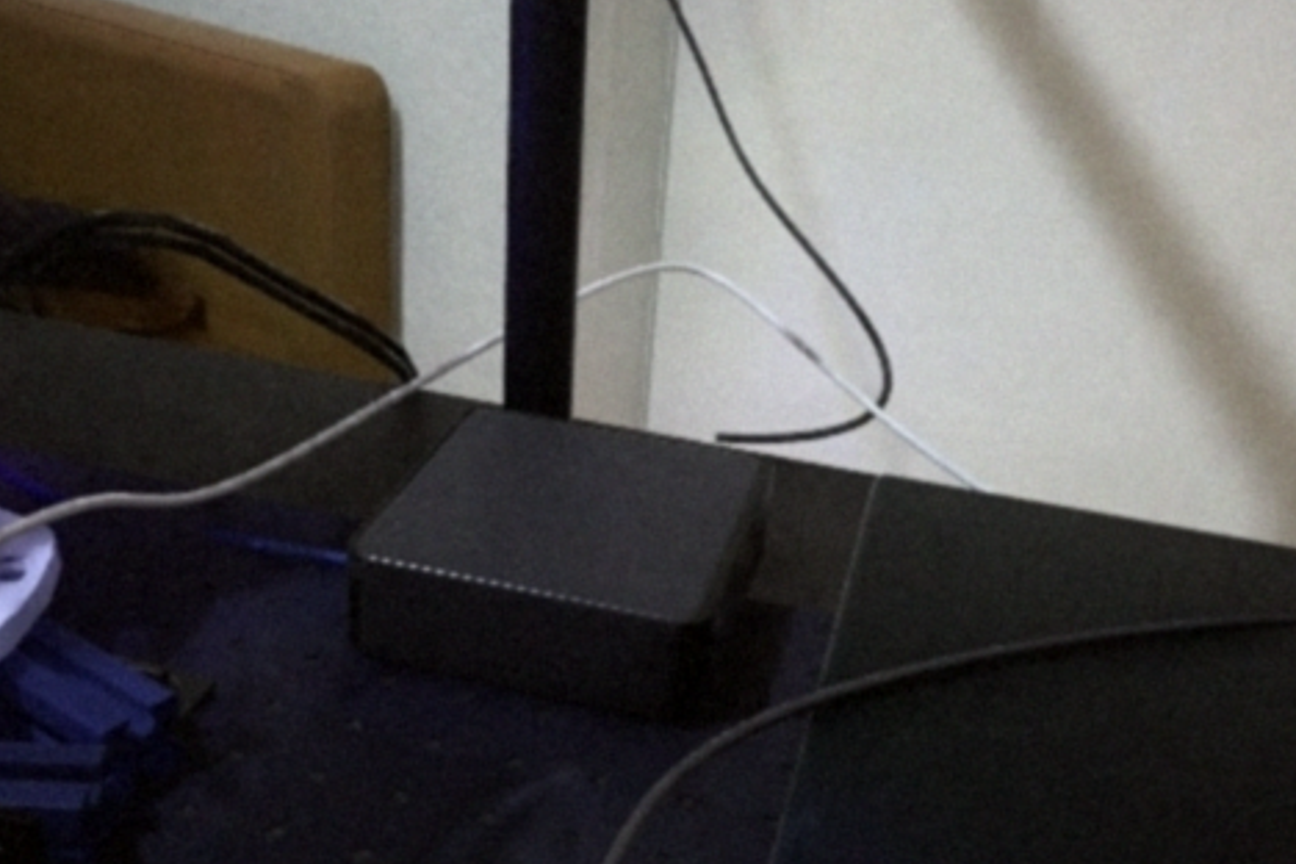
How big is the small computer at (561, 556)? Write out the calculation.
Actual size ≈ 12.1 cm
Endpoints: (371, 516), (744, 596)
Apparent size = √((744 − 371)² + (596 − 516)²) = 381 px
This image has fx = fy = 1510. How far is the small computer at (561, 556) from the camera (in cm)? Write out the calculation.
Depth = focal length × actual size ÷ apparent size = 1510 × 12.1 ÷ 381 = 48.0 cm
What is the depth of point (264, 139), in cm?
136.3
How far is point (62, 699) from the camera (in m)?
0.408
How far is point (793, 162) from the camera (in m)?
1.280
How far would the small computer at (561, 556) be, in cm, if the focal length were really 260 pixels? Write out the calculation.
Depth = focal length × actual size ÷ apparent size = 260 × 12.1 ÷ 381 = 8.3 cm
